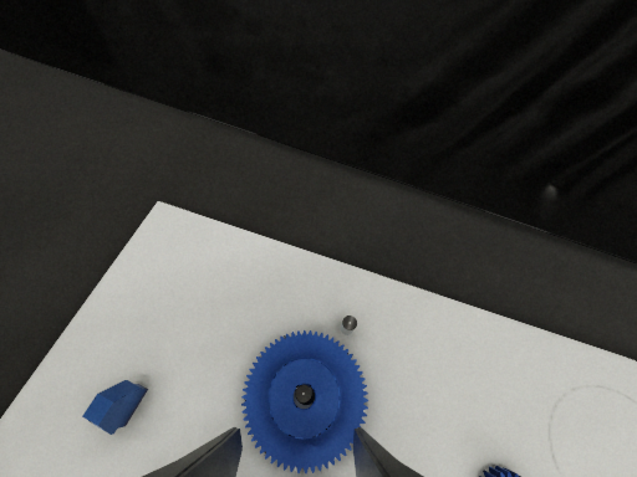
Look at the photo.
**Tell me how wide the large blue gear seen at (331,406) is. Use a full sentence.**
To fit around the large blue gear seen at (331,406), the fingers should spread 60 mm.

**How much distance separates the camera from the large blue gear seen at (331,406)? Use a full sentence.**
The distance from the camera to the large blue gear seen at (331,406) is 132 mm.

